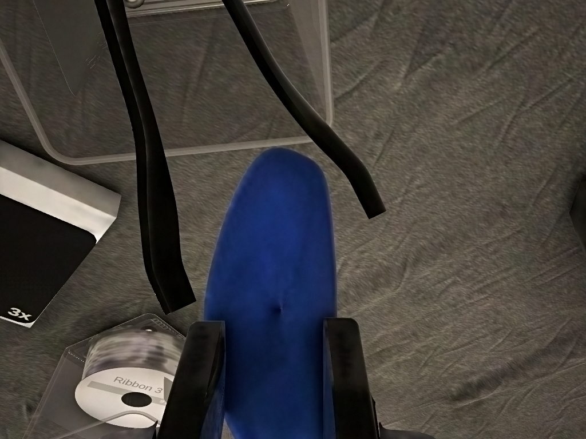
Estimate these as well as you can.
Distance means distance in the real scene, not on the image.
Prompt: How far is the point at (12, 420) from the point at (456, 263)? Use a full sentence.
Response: Going straight from the point at (12, 420) to the point at (456, 263) covers 14.9in.

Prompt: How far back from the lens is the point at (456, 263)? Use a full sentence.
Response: The photo places the point at (456, 263) at a depth of 16.0in.

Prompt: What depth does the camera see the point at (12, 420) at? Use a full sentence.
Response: Looking through the camera, the point at (12, 420) is about 20.6in away.

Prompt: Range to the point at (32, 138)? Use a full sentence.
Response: The point at (32, 138) lies at roughly 12.7in from the camera.

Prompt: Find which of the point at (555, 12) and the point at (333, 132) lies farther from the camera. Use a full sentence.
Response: As for the point at (555, 12) and the point at (333, 132), the farther away is the point at (555, 12).

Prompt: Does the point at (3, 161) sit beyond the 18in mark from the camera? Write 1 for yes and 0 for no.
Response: 0

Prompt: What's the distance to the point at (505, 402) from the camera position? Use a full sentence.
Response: The camera is separated from the point at (505, 402) by 21.1in.

